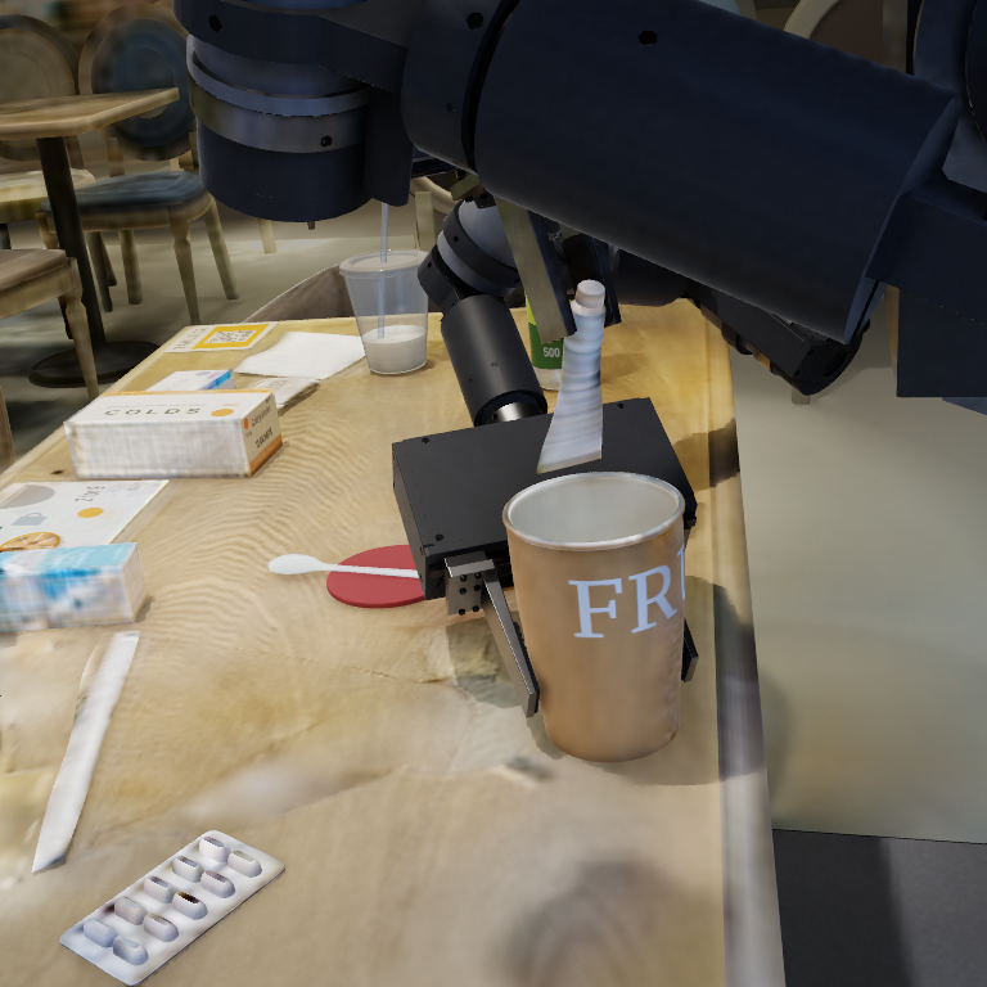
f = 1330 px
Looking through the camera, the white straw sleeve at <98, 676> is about 79.8 centimeters away.
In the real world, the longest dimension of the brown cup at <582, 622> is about 14.9 centimeters.
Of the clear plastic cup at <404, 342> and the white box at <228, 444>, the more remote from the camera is the clear plastic cup.
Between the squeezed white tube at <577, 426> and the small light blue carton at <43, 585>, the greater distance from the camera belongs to the small light blue carton.
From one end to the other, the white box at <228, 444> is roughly 17.7 centimeters.
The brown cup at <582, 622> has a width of 8.2 centimeters.
